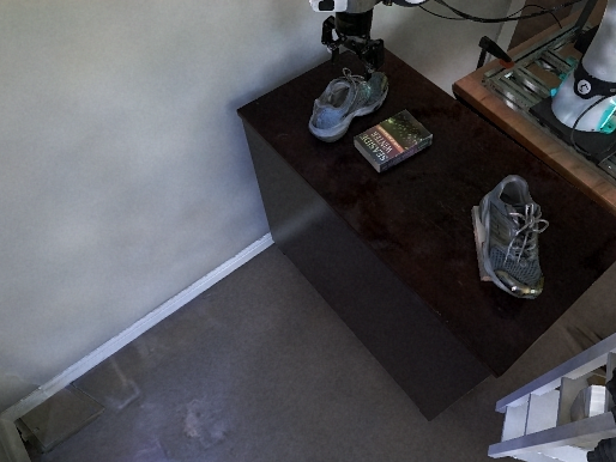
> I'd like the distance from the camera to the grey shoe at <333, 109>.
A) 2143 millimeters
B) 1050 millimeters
B)
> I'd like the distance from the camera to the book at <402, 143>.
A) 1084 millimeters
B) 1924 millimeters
A)
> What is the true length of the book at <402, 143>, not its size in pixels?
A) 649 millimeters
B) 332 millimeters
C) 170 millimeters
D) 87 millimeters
C)
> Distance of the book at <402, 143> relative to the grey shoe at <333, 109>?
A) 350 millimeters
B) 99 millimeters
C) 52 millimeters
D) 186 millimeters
D)
